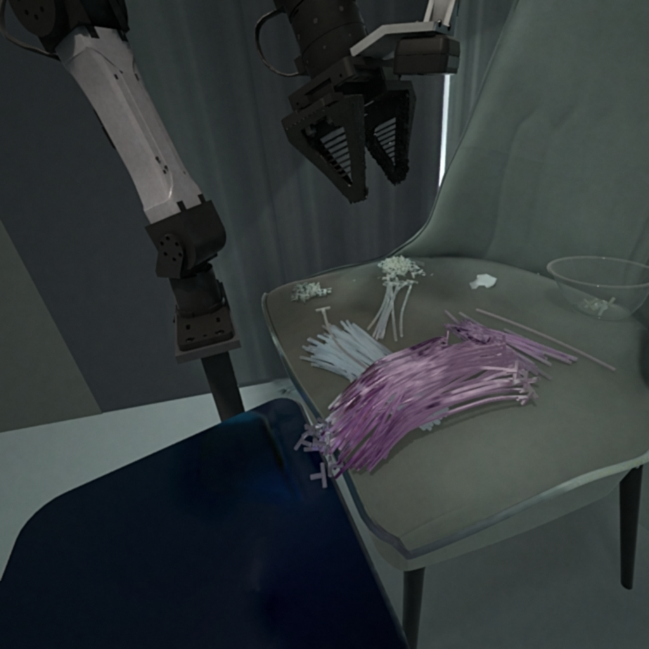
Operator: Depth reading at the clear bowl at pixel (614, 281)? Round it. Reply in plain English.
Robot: Roughly 19in.
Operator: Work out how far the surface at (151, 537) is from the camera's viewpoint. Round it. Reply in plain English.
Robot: About 15in.
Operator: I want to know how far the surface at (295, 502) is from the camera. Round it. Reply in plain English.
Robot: Roughly 15in from the viewpoint.
